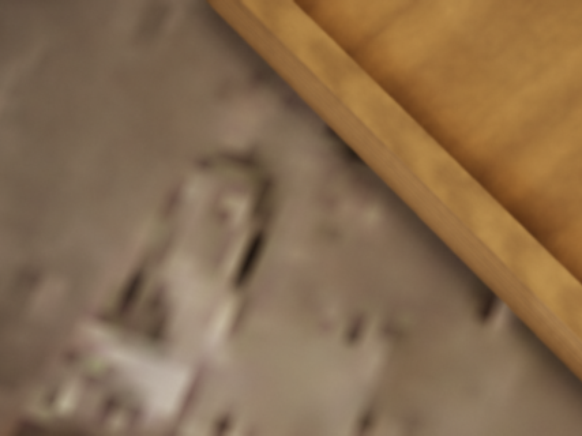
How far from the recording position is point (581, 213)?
1.105 ft

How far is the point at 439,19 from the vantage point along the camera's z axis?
35.6cm

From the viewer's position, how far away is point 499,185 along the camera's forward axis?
34.1 centimetres

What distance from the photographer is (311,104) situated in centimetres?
35.8

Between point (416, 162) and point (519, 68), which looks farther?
point (519, 68)

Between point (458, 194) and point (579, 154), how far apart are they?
0.04m

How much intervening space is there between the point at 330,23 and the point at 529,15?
0.04 metres

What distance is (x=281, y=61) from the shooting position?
354 millimetres

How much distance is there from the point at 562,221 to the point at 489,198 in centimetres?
2.3

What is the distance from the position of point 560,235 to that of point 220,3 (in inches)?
3.72

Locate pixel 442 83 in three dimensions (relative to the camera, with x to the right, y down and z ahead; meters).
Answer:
(0.033, -0.030, 0.351)

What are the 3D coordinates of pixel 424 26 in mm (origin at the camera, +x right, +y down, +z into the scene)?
(30, -43, 356)

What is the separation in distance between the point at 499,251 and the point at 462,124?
0.04 m

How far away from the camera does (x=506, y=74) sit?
1.148 ft

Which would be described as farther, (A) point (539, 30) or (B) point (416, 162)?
(A) point (539, 30)

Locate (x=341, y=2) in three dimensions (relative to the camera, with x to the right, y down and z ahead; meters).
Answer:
(0.011, -0.049, 0.361)

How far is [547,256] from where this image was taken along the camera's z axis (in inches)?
12.46

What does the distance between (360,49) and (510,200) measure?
49 millimetres

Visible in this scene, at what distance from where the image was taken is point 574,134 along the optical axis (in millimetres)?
343

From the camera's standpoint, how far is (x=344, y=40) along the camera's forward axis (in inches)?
14.06

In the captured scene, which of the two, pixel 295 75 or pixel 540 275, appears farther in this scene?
pixel 295 75
